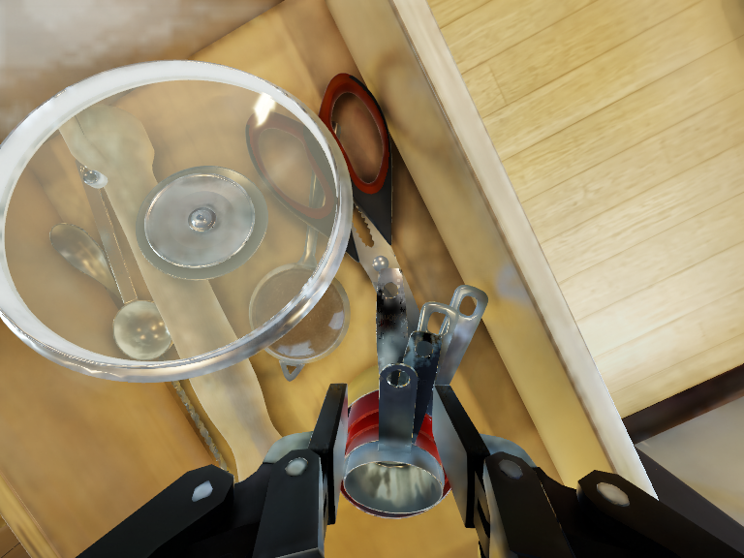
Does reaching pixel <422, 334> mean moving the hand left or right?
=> The answer is right.
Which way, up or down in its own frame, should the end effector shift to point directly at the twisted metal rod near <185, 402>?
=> In the tool frame, pointing straight at the twisted metal rod near <185, 402> requires the gripper to move down.
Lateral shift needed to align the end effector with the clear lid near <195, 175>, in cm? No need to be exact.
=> Estimate: 11 cm left.
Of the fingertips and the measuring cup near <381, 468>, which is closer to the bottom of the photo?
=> The measuring cup near <381, 468> is nearer the bottom of the photo than the fingertips.
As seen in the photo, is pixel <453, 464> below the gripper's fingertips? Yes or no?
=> Yes.
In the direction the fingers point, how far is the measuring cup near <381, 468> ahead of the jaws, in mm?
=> Roughly 66 mm.
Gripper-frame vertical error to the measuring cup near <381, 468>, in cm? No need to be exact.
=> In the end effector's frame, the vertical correction needed to align with the measuring cup near <381, 468> is 9 cm down.
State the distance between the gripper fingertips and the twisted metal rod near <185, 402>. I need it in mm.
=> Around 183 mm to the twisted metal rod near <185, 402>.
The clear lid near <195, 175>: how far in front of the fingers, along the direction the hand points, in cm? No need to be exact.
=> The clear lid near <195, 175>: 6 cm.
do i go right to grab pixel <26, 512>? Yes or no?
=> No
